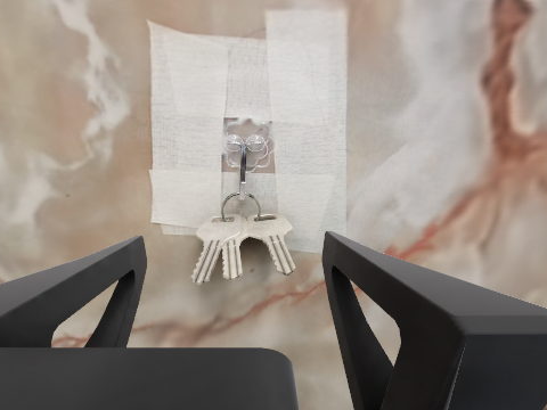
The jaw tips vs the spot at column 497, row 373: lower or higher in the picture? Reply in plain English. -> In the picture, the jaw tips appear higher than the spot at column 497, row 373.
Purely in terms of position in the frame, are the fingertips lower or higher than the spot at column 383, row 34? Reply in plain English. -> In the frame, the fingertips appear lower than the spot at column 383, row 34.
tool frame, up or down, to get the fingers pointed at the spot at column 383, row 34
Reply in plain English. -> You'd move up.
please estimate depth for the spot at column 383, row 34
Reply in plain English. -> I'd estimate 14 centimetres.
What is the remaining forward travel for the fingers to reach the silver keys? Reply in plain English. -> Estimated 3 centimetres.
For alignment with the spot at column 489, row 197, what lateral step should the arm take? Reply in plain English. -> Roughly 13 centimetres right.
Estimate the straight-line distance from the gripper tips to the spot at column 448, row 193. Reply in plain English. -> Around 12 centimetres, I'd say.
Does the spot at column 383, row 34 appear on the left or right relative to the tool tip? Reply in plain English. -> For the spot at column 383, row 34, it's right.
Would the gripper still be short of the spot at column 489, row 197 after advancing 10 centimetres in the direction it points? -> No.
